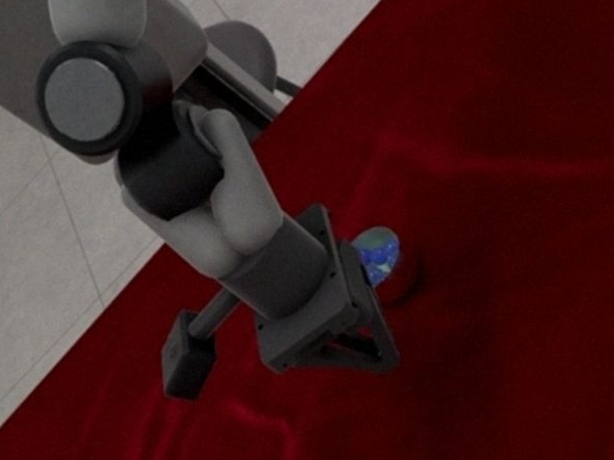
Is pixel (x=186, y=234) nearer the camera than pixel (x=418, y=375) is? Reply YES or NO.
YES
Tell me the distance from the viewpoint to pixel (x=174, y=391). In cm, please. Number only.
71.6
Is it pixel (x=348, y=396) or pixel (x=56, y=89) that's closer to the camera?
pixel (x=56, y=89)
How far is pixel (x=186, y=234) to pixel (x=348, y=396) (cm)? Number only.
23.1
